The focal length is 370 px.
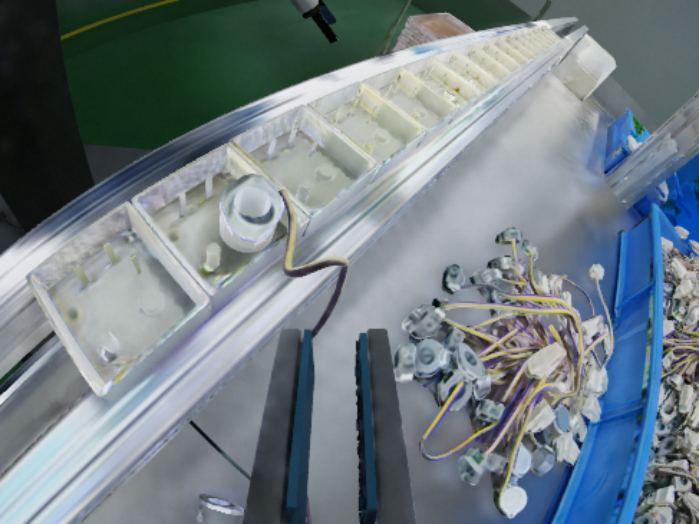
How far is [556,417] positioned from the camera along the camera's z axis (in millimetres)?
263

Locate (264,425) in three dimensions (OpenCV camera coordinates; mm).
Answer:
(-19, 37, 76)

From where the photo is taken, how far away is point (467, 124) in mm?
257

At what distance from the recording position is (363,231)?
0.171 m

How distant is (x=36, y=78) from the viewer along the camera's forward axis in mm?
314

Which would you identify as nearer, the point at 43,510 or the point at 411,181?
the point at 43,510

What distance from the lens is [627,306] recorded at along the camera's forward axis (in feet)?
1.288

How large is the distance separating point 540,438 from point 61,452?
35.1 cm

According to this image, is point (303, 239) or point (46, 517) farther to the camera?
point (303, 239)

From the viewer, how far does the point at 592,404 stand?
0.276 m

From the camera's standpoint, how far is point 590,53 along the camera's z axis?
29.35 inches

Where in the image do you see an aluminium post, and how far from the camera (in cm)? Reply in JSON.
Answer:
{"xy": [666, 139], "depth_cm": 48.0}

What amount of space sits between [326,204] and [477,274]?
22.5cm

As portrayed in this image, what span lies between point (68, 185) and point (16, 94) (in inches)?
9.38

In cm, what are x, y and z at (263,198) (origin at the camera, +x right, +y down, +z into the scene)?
(-3.3, -2.5, 13.8)

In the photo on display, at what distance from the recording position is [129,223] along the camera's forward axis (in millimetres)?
127

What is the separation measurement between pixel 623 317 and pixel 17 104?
83.1 cm

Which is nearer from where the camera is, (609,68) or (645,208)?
(645,208)
